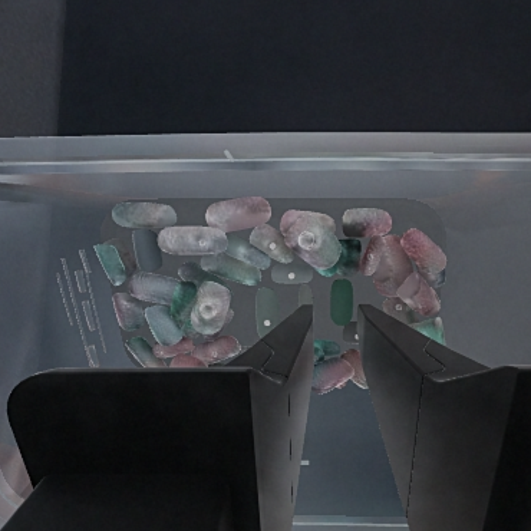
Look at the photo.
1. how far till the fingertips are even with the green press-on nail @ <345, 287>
The green press-on nail @ <345, 287> is 1.3 centimeters ahead.
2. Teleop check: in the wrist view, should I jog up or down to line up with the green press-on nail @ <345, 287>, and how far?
I'd say 0.6 centimeters up.
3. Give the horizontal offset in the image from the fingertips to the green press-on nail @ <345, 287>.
Just about 0.5 centimeters right.
